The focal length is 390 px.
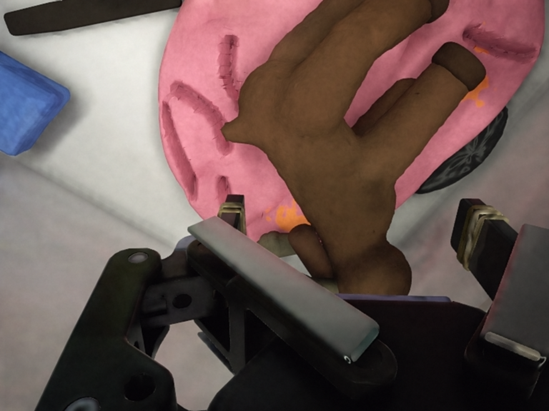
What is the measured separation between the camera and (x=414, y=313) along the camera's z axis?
0.302ft

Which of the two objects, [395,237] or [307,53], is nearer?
[307,53]

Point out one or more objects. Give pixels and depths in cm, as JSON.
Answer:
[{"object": "brown toy animal", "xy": [354, 167], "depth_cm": 18.8}]

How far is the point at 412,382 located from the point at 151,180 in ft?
0.74

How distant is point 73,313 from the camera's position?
19.4cm

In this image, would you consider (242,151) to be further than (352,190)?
Yes

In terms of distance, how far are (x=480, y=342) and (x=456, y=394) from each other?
1.1 centimetres

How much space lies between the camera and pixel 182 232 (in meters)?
0.28

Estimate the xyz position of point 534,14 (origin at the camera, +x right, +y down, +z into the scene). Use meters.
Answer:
(0.136, -0.100, 0.204)

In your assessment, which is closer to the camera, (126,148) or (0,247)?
(0,247)

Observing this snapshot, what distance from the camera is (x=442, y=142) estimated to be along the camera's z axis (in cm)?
23.2

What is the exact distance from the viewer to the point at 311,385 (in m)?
0.07

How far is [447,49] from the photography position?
0.19m

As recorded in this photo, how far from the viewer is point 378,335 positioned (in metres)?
0.07

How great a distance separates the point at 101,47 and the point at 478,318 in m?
0.24

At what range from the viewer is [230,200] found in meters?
0.15

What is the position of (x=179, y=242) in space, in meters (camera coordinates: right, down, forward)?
(-0.031, 0.012, 0.125)

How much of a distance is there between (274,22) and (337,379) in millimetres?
187
